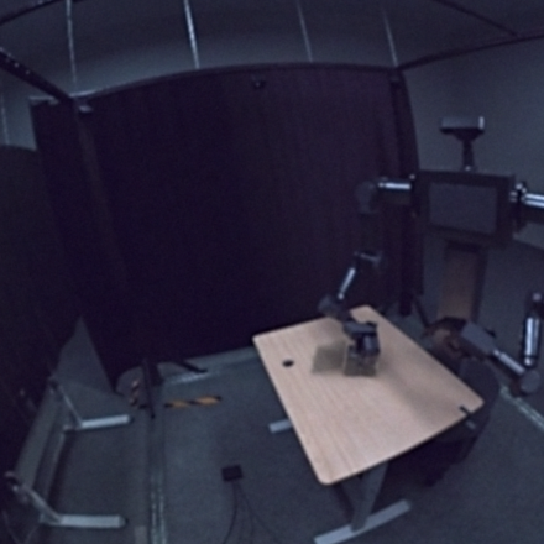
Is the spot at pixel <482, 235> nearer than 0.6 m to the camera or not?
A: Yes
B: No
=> B
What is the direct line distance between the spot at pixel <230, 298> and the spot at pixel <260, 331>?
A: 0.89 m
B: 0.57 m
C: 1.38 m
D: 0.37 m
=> D
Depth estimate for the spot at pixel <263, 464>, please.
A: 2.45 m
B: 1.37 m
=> B
